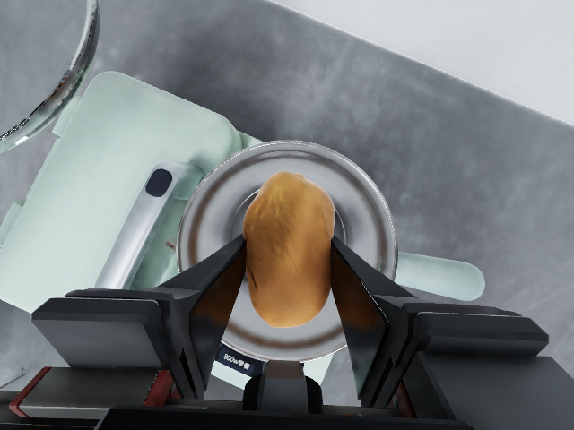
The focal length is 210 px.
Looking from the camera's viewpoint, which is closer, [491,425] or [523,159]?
[491,425]

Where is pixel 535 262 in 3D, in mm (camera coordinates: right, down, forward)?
(338, 65, 287)

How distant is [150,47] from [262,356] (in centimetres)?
42.4

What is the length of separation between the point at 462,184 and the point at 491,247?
0.308ft

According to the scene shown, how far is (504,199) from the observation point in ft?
0.96

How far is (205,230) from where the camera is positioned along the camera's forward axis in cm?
18.3

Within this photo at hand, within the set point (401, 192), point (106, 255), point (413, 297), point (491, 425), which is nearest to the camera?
point (491, 425)

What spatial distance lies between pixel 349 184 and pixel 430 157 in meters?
0.20

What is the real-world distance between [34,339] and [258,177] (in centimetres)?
38.0

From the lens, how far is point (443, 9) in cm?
24.7

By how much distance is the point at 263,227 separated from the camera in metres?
0.11

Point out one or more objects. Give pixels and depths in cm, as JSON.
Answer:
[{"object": "brown potato", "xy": [295, 228], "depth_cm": 11.0}]

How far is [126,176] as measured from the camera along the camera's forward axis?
0.21 m

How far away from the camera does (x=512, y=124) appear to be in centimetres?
30.0

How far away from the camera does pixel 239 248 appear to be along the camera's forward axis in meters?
0.11

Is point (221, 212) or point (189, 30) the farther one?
point (189, 30)

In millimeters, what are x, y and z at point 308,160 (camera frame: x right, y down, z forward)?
(17, -44, 173)

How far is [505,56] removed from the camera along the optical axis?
26.5 cm
